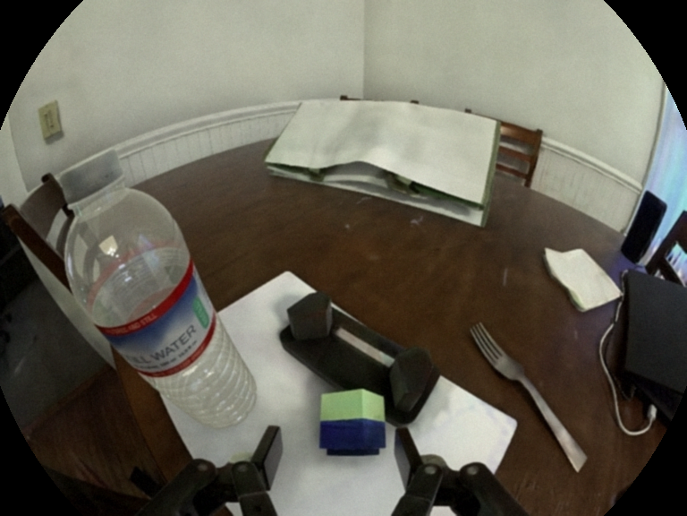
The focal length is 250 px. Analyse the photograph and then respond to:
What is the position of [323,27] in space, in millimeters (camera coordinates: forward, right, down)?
(964, -109, -1249)

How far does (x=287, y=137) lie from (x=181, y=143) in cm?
55.4

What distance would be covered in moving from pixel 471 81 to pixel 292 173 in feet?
3.80

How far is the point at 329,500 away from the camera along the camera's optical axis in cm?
11.4

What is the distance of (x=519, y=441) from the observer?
0.450 ft

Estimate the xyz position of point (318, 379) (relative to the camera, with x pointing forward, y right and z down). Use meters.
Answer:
(0.195, -0.021, 0.102)

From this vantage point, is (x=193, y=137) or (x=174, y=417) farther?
(x=193, y=137)

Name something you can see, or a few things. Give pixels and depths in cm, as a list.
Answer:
- toy bricks [348,432]: 12.6 cm
- white napkin [592,293]: 25.9 cm
- clear water bottle [125,245]: 6.5 cm
- black speaker [629,249]: 33.4 cm
- silver fork [510,370]: 18.8 cm

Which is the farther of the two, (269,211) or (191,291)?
(269,211)

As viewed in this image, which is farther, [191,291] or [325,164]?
[325,164]

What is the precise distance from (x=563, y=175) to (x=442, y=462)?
1452mm

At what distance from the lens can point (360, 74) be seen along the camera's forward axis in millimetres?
1342

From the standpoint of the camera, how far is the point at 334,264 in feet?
1.08

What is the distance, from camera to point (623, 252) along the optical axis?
0.35 metres

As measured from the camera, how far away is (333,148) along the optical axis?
0.53 m

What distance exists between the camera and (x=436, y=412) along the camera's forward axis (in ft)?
0.55

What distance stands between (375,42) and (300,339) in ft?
5.70

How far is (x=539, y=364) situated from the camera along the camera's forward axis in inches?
7.65
